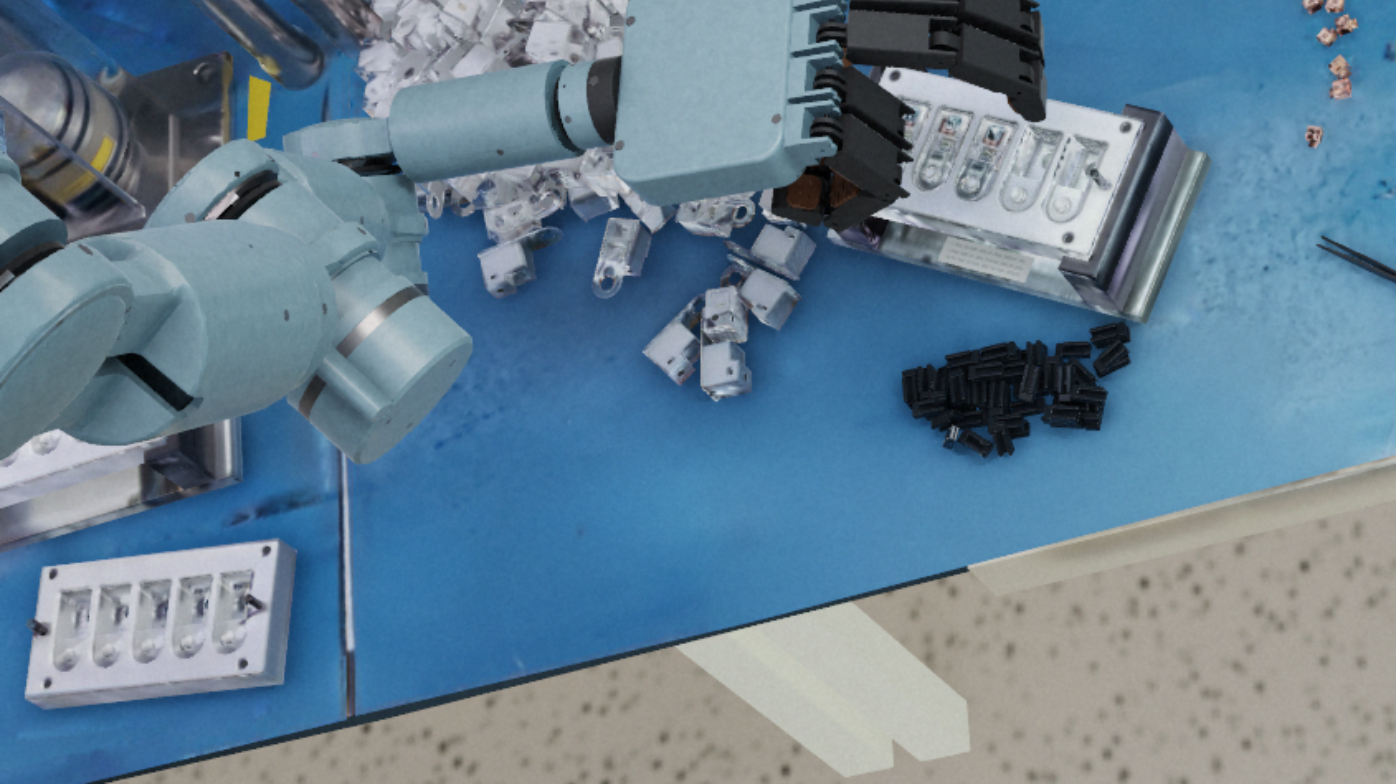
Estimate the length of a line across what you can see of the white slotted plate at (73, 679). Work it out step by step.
Actual span ≈ 8.0 cm
Edges: (153, 552), (168, 696)
Span in pixels = √((168 - 153)² + (696 - 552)²) = 145 px
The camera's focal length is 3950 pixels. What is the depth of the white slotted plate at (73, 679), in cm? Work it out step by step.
Depth = focal length × actual span / span in pixels = 3950 × 8.0 / 145 = 217.9 cm
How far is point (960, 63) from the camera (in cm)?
185.1
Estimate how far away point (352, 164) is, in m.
1.937
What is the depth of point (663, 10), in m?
1.888
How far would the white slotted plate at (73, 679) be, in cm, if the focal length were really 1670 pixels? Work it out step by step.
Depth = focal length × actual span / span in pixels = 1670 × 8.0 / 145 = 92.1 cm
